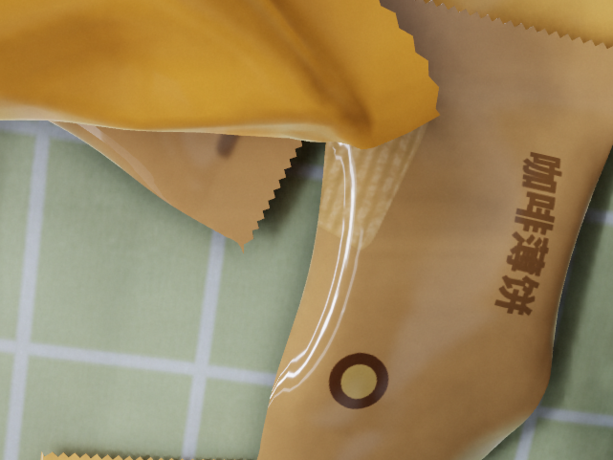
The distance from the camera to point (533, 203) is 15.7 cm.
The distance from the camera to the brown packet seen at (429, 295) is 15.5 cm.
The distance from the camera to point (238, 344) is 17.4 cm.
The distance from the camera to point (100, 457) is 17.4 cm.
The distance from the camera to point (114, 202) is 16.7 cm.
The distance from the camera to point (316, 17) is 10.4 cm.
